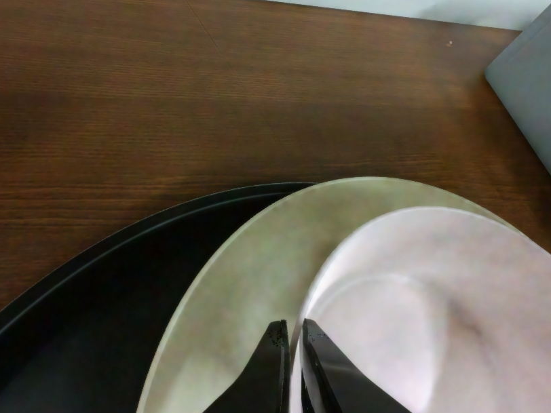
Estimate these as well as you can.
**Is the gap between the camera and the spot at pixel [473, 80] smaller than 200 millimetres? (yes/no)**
no

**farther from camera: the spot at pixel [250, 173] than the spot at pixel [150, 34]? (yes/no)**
no

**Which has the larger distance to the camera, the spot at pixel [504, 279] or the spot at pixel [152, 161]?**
spot at pixel [152, 161]

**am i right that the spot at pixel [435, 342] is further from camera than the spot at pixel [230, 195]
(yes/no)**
no

